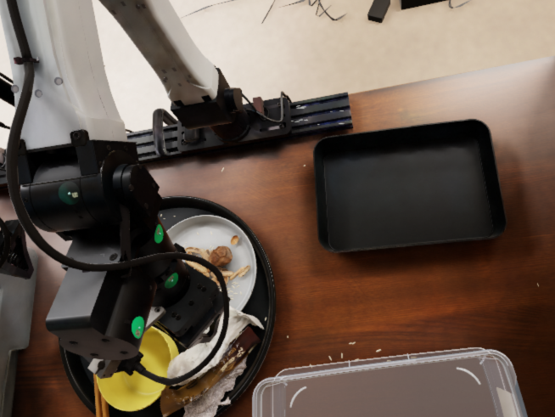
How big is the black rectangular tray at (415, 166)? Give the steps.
Actual size ≈ 27.5 cm
Opposite edges: (315, 193), (498, 177)
Apparent size = √((498 - 315)² + (193 - 177)²) = 184 px
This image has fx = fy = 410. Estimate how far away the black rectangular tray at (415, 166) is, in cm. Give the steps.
Depth = focal length · actual size / apparent size = 410 · 27.5 / 184 = 61.3 cm
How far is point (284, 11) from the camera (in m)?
1.697
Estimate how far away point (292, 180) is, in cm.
68.8
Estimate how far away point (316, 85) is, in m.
1.580
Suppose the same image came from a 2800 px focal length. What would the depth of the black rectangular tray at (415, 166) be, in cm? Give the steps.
Depth = focal length · actual size / apparent size = 2800 · 27.5 / 184 = 418.5 cm
